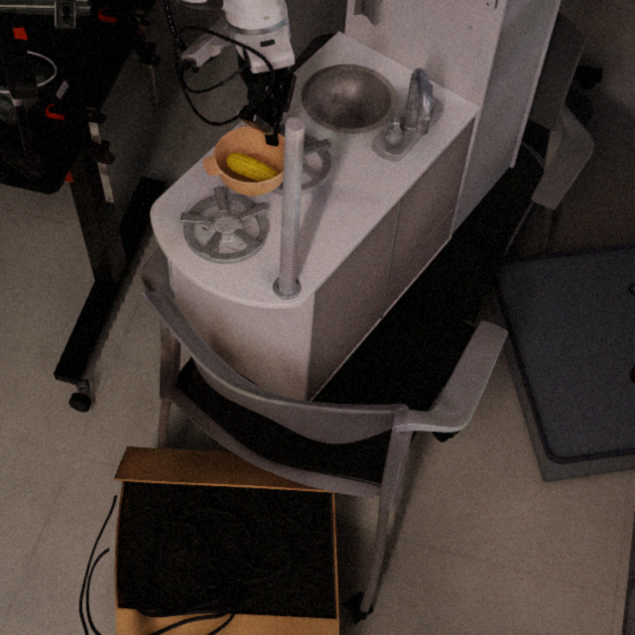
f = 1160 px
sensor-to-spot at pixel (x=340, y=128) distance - 1.96 m
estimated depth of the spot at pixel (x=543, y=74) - 2.31 m
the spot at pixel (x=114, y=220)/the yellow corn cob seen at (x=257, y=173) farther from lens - the spot at pixel (x=114, y=220)
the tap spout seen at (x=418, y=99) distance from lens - 1.90 m
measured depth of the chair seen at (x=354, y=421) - 1.93 m
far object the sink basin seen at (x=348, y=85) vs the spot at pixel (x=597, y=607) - the spot at pixel (x=597, y=607)
